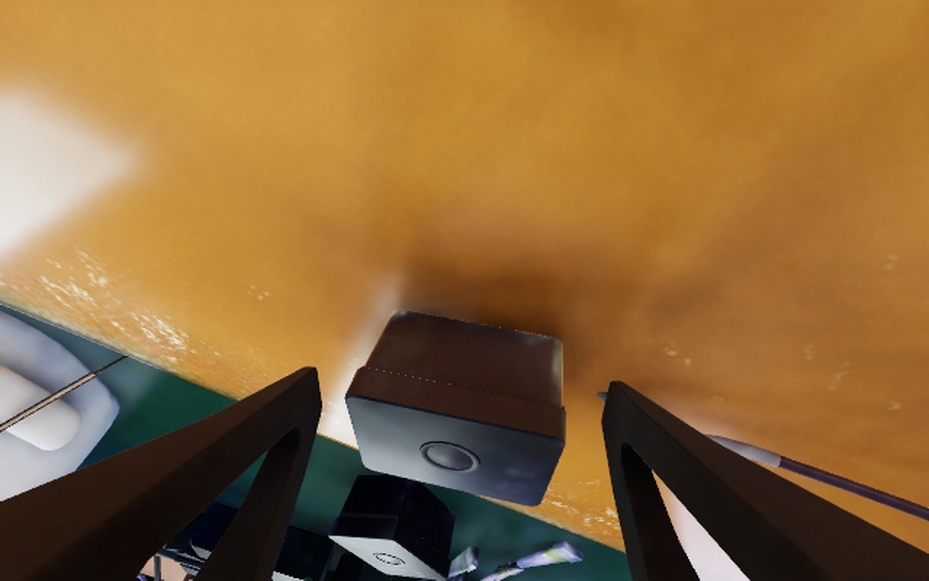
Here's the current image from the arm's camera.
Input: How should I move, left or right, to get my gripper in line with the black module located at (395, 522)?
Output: left
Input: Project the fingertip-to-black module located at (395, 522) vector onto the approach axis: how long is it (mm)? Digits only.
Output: 38
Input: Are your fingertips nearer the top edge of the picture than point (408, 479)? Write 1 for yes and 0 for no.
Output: 1
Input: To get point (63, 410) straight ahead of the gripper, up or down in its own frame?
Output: down
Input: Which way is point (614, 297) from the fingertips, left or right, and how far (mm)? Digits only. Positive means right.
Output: +37
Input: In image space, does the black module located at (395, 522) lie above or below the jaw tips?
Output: below
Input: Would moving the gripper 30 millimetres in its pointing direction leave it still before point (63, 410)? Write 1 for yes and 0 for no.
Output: 1
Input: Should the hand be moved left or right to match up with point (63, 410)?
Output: left
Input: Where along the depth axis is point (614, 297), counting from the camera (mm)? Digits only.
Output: 107
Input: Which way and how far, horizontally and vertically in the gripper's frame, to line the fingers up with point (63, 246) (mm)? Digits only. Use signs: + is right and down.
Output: [-125, -24]
